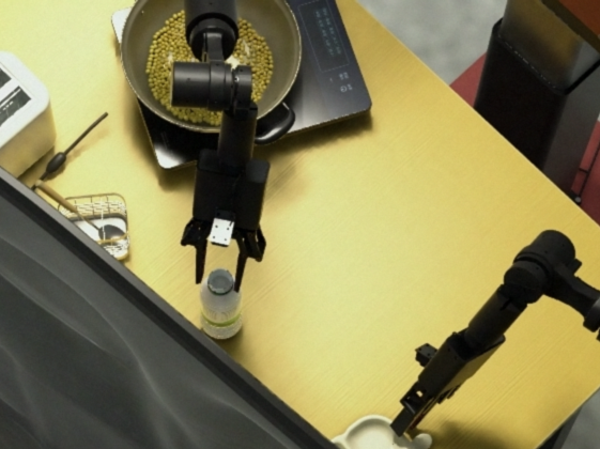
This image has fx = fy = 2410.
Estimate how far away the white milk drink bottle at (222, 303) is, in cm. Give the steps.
Actual span ≈ 6.0 cm
Opposite edges: (200, 303), (241, 303)
Apparent span = 241 - 200 = 41 px
Depth = focal length · actual span / apparent span = 2410 · 6.0 / 41 = 352.7 cm
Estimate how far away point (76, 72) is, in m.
3.69
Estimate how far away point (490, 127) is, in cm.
365.1
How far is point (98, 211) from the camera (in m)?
3.58
